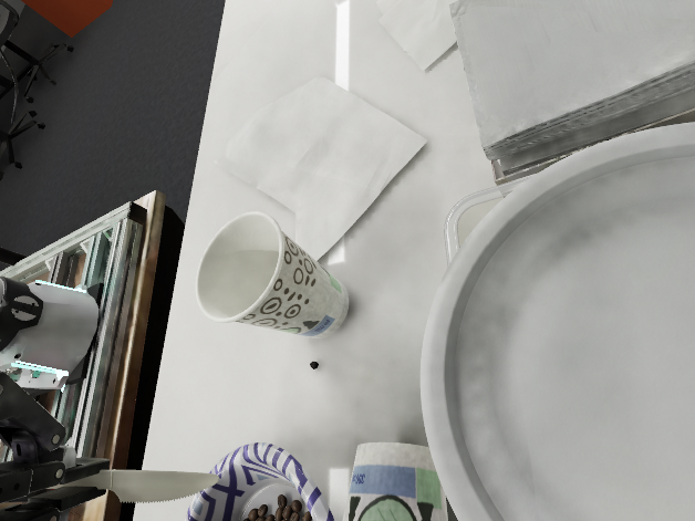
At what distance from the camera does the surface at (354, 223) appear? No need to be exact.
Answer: 18 inches
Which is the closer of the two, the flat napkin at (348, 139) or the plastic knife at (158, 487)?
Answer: the plastic knife
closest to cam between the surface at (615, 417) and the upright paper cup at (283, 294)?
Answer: the surface at (615, 417)
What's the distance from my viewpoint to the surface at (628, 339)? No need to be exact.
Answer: 8 inches
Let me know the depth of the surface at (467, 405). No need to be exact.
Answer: 9 inches
